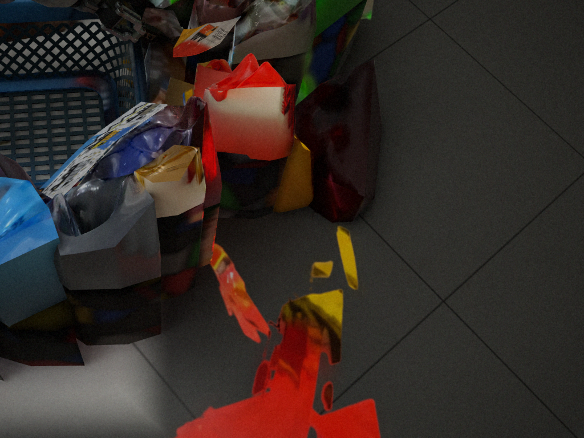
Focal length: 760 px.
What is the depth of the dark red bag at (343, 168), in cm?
118.8
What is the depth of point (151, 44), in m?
1.097
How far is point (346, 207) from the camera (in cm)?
115.2
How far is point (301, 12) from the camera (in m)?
1.057
